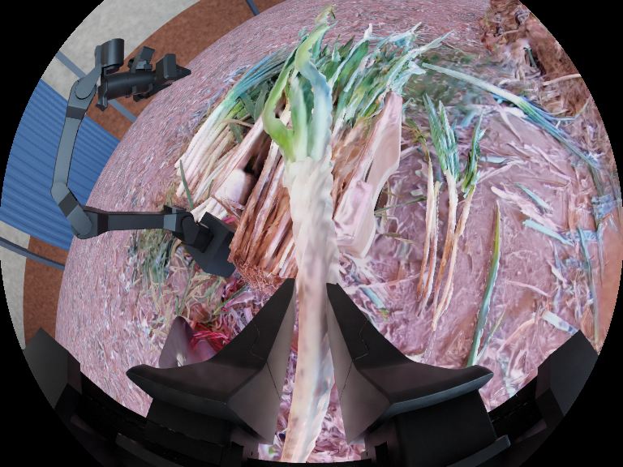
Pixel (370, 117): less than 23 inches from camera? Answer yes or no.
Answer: Yes
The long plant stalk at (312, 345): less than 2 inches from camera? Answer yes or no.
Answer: No
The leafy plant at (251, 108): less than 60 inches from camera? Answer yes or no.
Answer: Yes
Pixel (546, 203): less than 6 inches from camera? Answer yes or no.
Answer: No
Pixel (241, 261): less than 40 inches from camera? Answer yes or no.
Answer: Yes
